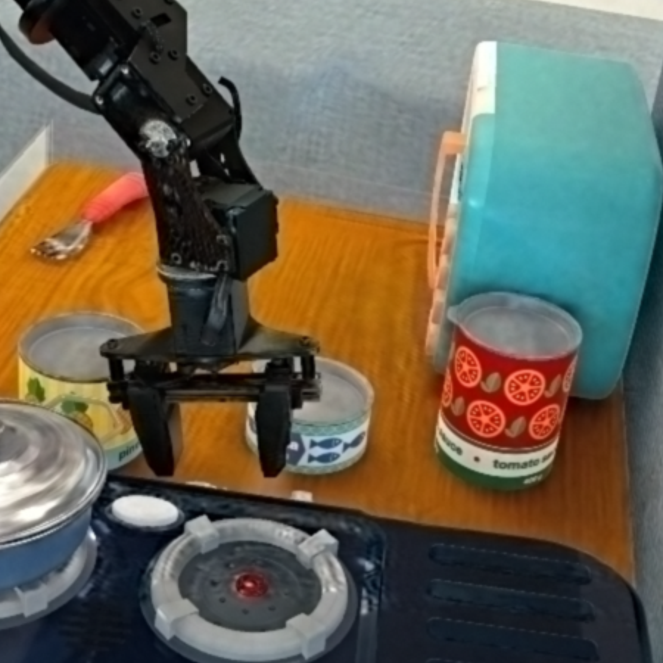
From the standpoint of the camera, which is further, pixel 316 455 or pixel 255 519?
pixel 316 455

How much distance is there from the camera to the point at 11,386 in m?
0.768

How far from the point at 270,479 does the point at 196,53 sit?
17.79 inches

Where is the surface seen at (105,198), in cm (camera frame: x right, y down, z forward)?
(-15.1, -8.9, 93.4)

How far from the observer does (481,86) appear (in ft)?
2.649

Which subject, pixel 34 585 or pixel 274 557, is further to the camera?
pixel 274 557

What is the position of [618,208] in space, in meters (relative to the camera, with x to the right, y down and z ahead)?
(0.152, -0.065, 0.730)

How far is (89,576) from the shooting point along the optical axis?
1.933 ft

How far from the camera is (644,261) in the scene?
2.430ft

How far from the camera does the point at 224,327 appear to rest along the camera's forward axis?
63.5cm

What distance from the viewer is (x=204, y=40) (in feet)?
3.496

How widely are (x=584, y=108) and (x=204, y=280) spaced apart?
289 mm

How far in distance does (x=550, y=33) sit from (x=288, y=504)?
22.29 inches

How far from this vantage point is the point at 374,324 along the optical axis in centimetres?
86.5

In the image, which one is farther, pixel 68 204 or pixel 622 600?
pixel 68 204

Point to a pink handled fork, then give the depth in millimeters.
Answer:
[124, 195], 940 millimeters

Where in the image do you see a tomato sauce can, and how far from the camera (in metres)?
[519, 376], 0.698 metres

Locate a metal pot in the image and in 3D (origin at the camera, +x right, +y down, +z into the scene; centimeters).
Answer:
(8, 567), at (-12.5, 9.1, 54.9)

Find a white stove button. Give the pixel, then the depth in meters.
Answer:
[128,509], 0.622 meters

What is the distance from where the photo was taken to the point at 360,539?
627mm

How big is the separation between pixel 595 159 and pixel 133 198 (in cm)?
34.8
